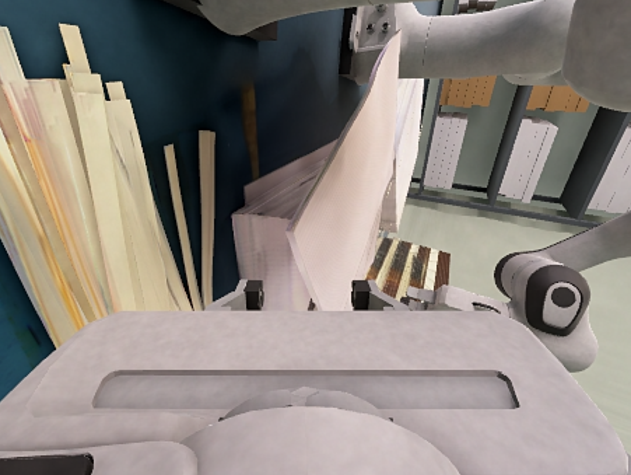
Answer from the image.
### camera to pixel (119, 251) distance pls
[A] 23.1 cm
[B] 47.7 cm
[C] 11.2 cm
[D] 98.3 cm
[A] 23.1 cm

### Measure how far the cream strips at (202, 133) and pixel (567, 352) are from each other.
[A] 61.5 cm
[B] 248.9 cm
[C] 123.8 cm
[D] 500.4 cm
[A] 61.5 cm

### If I'm looking through this camera, how far away is pixel (484, 21)?
[A] 49.8 cm
[B] 26.7 cm
[C] 92.8 cm
[A] 49.8 cm

